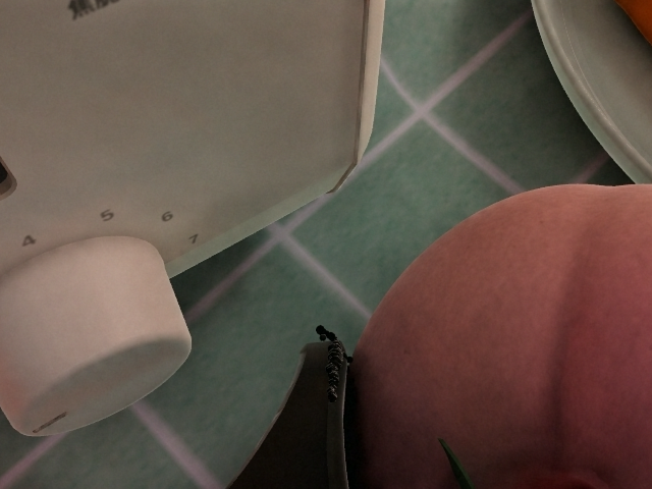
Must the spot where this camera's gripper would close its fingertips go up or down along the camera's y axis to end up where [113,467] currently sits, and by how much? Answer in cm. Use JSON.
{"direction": "down", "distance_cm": 2.1}

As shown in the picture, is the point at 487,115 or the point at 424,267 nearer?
the point at 424,267

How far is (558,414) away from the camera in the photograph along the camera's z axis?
0.274 feet

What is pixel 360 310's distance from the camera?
0.540 feet

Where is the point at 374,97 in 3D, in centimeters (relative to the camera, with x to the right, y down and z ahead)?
(0.8, -2.4, 12.5)

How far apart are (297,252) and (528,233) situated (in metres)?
0.082

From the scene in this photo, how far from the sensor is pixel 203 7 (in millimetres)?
84

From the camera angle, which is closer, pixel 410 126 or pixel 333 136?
pixel 333 136

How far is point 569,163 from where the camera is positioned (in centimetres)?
18.2

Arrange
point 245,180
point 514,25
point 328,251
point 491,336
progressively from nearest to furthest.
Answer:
point 491,336
point 245,180
point 328,251
point 514,25

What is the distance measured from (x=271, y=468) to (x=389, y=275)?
0.094 meters

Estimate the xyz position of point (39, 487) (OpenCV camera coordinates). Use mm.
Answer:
(-55, 47, 148)

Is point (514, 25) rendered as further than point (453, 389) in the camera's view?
Yes

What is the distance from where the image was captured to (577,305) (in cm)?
8.5

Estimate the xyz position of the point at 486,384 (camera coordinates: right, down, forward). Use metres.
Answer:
(0.018, 0.016, 0.087)

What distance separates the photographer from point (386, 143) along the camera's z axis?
0.183 m

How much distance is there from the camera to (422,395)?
0.093 m

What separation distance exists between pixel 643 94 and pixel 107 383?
0.457ft

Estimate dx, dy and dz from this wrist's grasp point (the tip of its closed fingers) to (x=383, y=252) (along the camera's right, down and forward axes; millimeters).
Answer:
(-27, -21, 52)

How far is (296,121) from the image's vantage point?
11.2 centimetres

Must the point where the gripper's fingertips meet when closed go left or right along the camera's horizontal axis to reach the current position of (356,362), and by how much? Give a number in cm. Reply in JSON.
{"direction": "left", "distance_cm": 3.5}

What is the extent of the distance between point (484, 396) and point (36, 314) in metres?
0.058

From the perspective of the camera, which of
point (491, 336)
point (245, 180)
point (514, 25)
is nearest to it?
point (491, 336)

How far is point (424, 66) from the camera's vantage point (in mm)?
189

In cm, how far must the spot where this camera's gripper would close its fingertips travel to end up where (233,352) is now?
7.2

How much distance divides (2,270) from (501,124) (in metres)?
0.125

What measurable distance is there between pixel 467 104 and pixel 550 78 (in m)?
0.023
